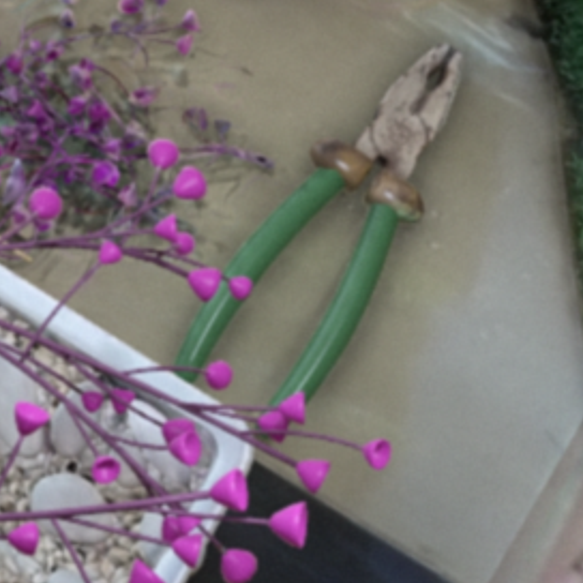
Q: please estimate depth for the green handled pliers located at column 399, row 118
(in meters)
A: Approximately 0.73 meters.
Q: please estimate depth for the surface at column 93, row 346
(in meters)
A: Approximately 0.58 meters.
Q: please estimate depth for the surface at column 498, row 264
(in meters)
A: Approximately 0.74 meters.
